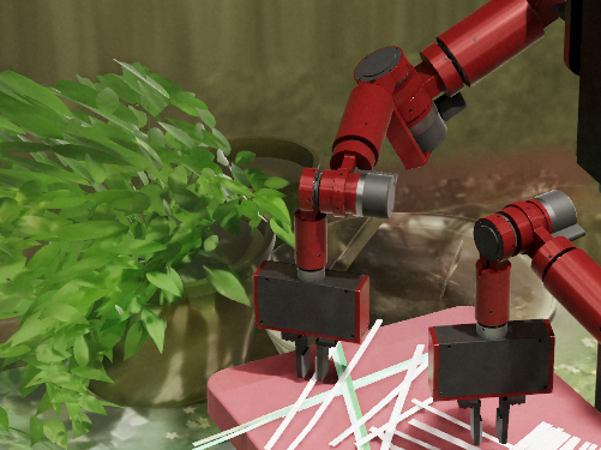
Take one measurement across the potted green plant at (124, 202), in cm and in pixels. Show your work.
Actual size ≈ 64.3 cm
Edges: (124, 62), (124, 405)
Size in the image = 405 - 62 = 343 px
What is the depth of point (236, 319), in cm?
369.4
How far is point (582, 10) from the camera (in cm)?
271.1
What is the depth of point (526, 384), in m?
2.59
